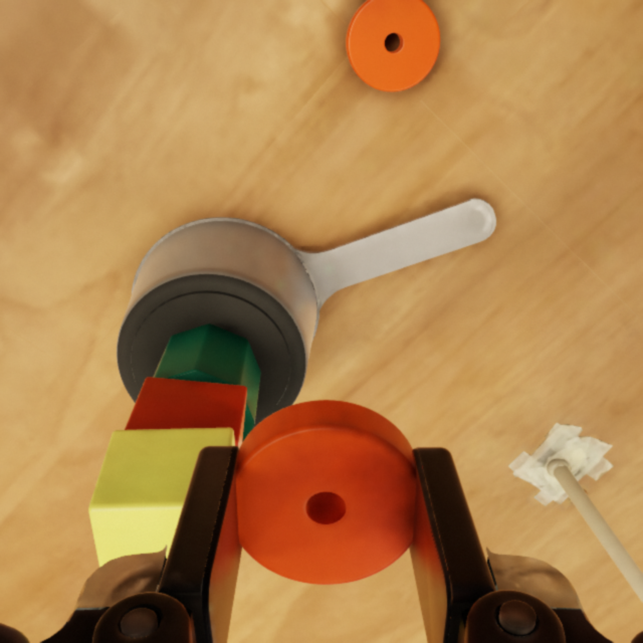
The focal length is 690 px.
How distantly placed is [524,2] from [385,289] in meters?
0.131

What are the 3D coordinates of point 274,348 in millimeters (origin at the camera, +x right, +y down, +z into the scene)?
(-18, 10, 265)

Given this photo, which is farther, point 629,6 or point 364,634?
point 364,634

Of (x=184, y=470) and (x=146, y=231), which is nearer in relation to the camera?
(x=184, y=470)

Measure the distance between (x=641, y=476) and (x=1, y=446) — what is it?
33.4 cm

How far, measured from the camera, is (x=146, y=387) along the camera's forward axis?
0.717 feet

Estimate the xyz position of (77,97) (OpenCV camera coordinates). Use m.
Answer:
(-0.100, -0.092, 0.283)

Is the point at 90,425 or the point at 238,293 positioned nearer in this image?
the point at 238,293

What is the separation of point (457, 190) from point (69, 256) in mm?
175

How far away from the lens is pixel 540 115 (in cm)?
29.0

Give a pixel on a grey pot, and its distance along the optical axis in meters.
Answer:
(239,273), 0.260 meters

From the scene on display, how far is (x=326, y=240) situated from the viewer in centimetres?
31.0

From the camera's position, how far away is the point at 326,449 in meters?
0.121

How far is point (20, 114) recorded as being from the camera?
285 millimetres

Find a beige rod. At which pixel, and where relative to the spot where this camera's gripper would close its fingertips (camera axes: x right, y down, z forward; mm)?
(637, 584), offset (135, 81, 162)

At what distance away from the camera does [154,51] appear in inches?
10.88

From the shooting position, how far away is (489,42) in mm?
278

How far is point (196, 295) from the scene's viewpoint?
0.256 meters

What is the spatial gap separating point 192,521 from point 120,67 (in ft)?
0.739
